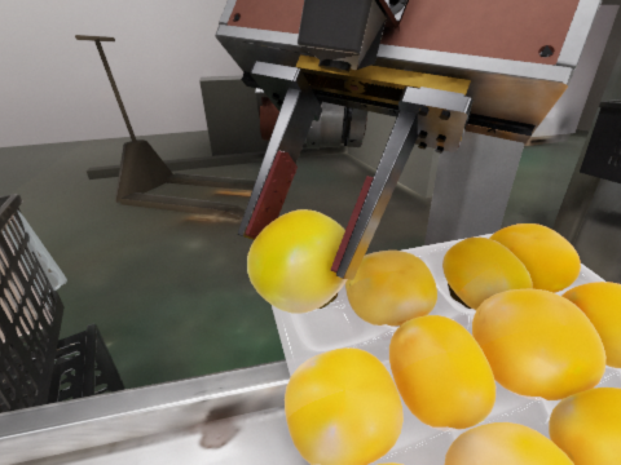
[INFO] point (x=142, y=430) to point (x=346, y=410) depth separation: 5cm
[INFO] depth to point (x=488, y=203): 83cm
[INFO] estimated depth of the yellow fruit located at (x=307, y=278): 13cm
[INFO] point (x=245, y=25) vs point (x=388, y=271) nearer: point (x=245, y=25)
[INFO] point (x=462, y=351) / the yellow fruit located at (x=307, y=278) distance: 8cm
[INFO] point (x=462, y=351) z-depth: 14cm
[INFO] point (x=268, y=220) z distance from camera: 16cm
